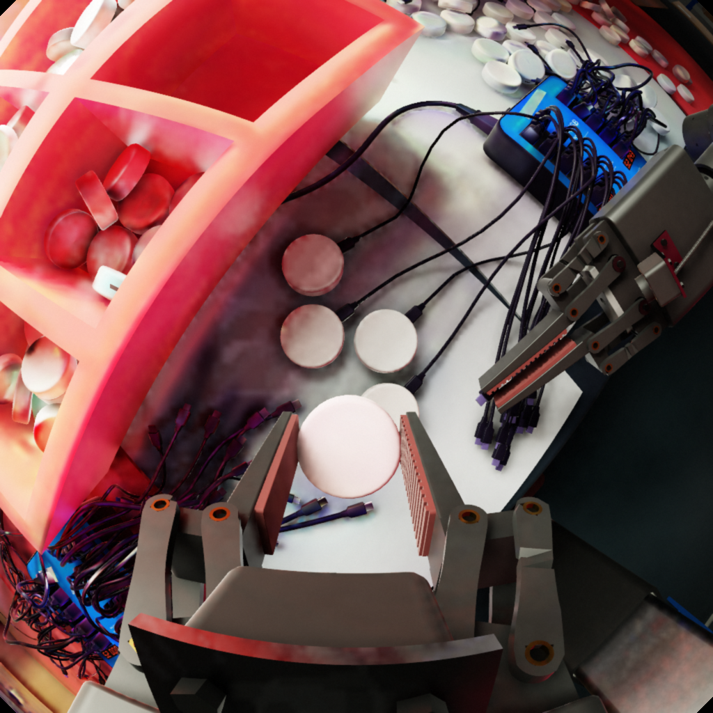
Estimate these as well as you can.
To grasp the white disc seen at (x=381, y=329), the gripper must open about 49 mm.
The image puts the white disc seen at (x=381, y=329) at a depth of 257 mm.
